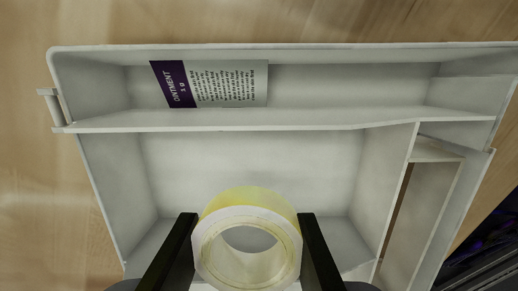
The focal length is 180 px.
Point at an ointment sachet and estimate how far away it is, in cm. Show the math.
Pixel: (250, 75)
Opposite edges: (159, 84), (267, 82)
Size in the image = sqrt((267 - 159)^2 + (84 - 82)^2) = 108 px
Real size: about 6.2 cm
Depth = focal length * real size / size in the image = 180 * 6.2 / 108 = 10.3 cm
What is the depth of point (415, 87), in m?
0.116
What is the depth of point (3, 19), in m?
0.104
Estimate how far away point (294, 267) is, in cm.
7.0
